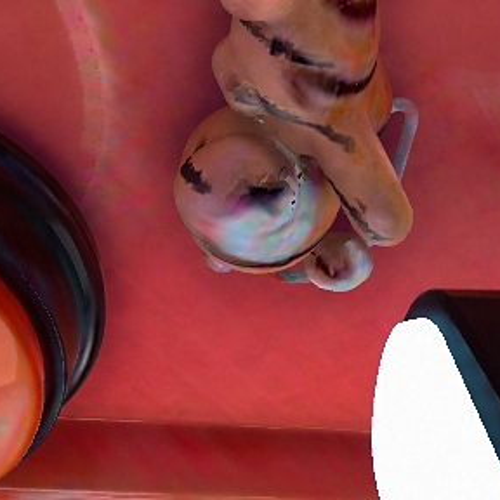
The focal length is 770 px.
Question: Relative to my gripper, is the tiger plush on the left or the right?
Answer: Right, no doubt.

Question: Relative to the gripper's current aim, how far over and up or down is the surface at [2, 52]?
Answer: Move 3.1 cm to the left and 1.3 cm up.

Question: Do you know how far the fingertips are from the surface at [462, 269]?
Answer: approx 9.9 cm

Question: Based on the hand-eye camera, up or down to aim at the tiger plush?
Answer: Up from the camera's view.

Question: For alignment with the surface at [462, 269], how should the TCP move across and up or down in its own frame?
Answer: The sideways and vertical offset from the gripper's axis to the surface at [462, 269] is 6.0 cm to the right and 3.2 cm down.

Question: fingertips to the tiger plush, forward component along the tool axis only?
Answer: 3.9 cm along the approach axis.

